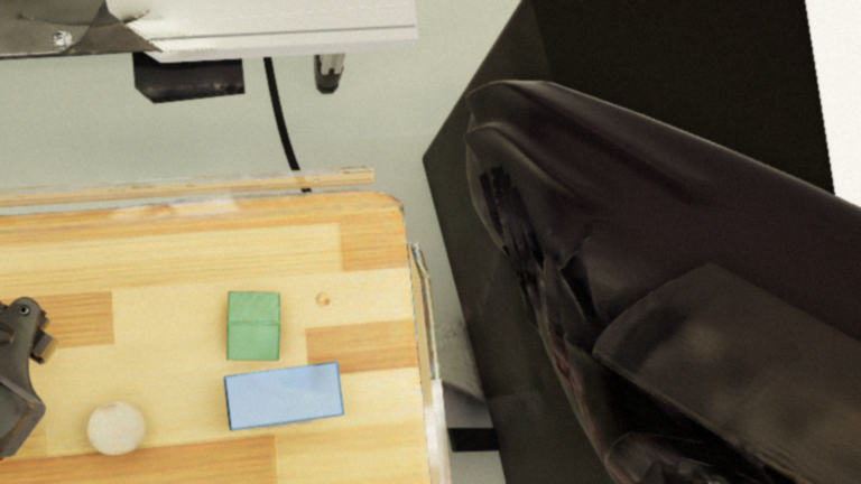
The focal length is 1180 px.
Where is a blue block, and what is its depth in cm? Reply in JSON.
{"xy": [320, 392], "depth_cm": 62.4}
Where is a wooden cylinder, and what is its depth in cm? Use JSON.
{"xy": [112, 420], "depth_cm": 63.2}
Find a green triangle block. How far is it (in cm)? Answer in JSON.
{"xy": [247, 307], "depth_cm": 67.2}
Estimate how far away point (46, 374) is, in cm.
65.9
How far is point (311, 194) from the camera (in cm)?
70.0
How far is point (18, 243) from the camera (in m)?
0.669
